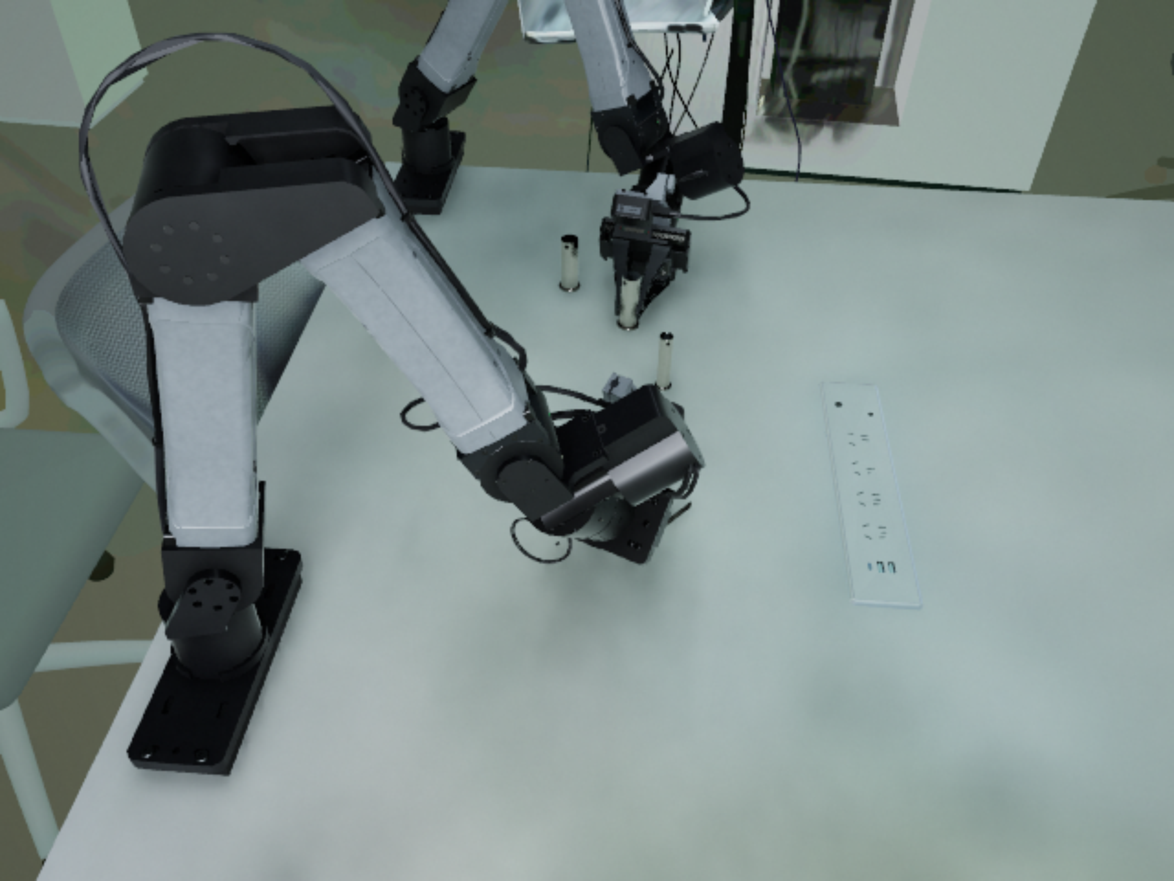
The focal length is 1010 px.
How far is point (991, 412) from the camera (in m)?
1.030
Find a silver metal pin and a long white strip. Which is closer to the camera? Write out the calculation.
Silver metal pin: pixel (626, 322), depth ≈ 112.3 cm
Long white strip: pixel (877, 564), depth ≈ 87.4 cm
Depths: 87.4 < 112.3
Closer to the camera: long white strip
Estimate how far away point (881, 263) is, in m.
1.240
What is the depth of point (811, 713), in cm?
76.4
